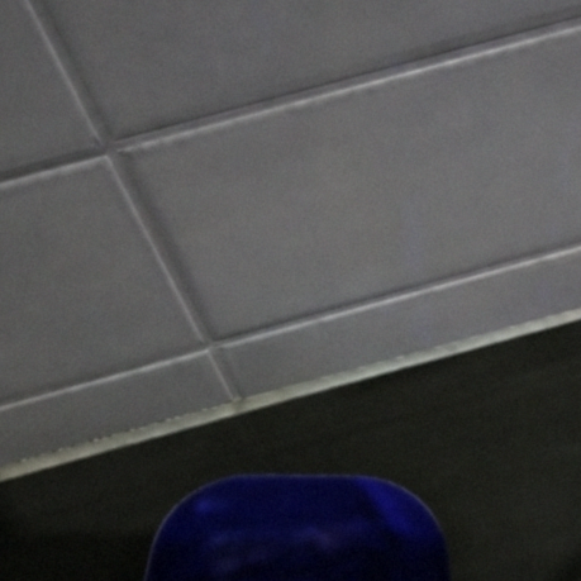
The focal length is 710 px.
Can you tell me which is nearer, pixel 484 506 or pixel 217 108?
pixel 217 108

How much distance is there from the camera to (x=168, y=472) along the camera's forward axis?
23.5cm

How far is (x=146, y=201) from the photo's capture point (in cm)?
18.0

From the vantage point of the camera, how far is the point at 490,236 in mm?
207

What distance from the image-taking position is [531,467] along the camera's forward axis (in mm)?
207

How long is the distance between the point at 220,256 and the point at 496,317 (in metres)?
0.098

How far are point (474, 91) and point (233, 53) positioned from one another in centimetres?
5.8

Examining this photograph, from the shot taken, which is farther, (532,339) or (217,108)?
(532,339)

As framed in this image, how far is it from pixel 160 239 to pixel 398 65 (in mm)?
74

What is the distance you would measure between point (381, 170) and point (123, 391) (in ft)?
0.357

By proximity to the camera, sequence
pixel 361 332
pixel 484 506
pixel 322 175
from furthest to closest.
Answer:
pixel 361 332
pixel 484 506
pixel 322 175

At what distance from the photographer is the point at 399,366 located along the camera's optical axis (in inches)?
9.50

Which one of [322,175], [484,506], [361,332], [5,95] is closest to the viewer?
[5,95]

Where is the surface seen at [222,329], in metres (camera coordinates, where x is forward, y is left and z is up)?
(0.217, 0.020, -0.012)

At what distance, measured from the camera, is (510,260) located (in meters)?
0.216

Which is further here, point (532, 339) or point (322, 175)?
point (532, 339)

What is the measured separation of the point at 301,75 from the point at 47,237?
0.074 meters

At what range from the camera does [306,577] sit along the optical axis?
0.153m

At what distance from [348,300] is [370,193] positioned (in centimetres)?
4.0

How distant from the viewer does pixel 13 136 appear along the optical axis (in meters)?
0.163

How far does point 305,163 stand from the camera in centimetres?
17.9

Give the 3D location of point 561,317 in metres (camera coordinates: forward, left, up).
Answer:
(0.239, -0.093, -0.009)

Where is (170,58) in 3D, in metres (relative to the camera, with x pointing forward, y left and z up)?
(0.155, 0.025, 0.048)
